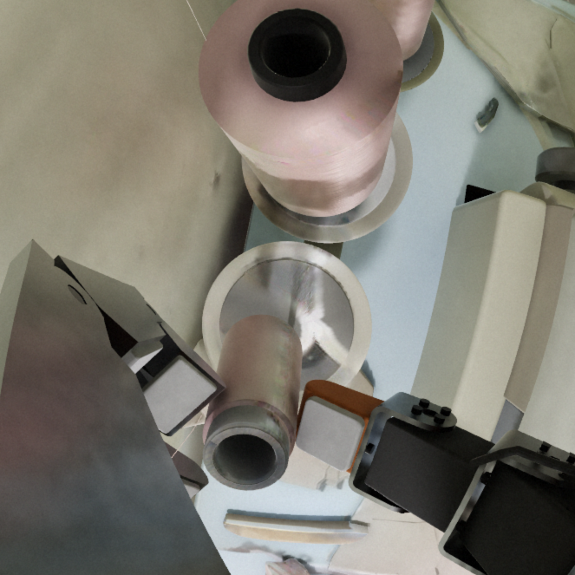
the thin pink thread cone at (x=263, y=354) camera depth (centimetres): 17.2
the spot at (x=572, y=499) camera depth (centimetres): 7.9
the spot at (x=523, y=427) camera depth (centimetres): 23.4
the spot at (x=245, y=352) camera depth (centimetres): 17.4
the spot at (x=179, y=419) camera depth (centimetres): 13.1
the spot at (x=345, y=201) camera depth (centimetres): 23.5
